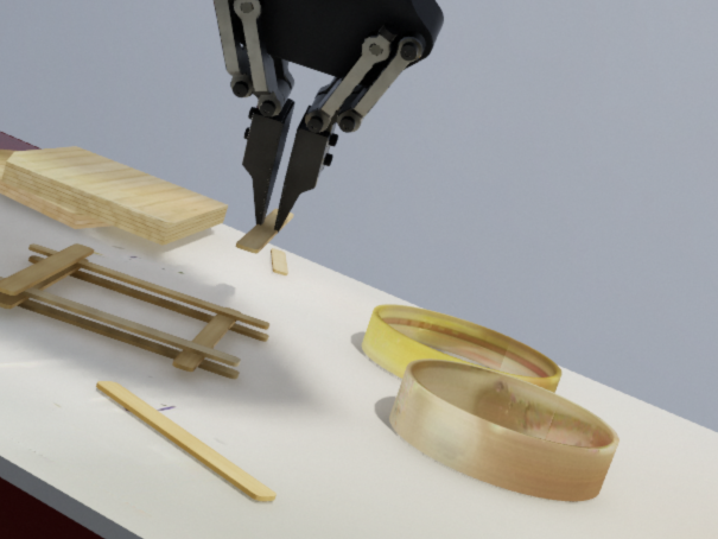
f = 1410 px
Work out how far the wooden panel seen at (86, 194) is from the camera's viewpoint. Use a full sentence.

The wooden panel seen at (86, 194) is at a depth of 72.9 cm.

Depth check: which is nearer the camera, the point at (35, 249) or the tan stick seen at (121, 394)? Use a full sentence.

When the point at (35, 249) and the tan stick seen at (121, 394) are compared by distance to the camera, the closer is the tan stick seen at (121, 394).

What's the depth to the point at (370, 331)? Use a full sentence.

In camera coordinates, the point at (370, 331) has a depth of 66.3 cm.

